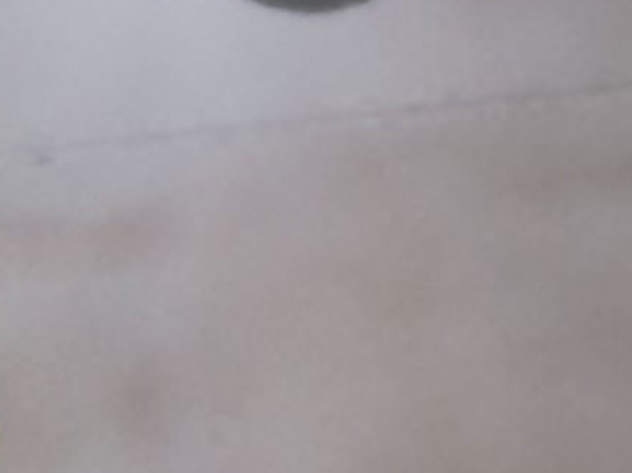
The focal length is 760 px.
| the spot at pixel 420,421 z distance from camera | 0.15 metres. |
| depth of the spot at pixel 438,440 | 0.15 metres. |
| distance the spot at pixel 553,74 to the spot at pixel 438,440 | 0.08 metres. |
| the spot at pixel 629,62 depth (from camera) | 0.17 metres. |
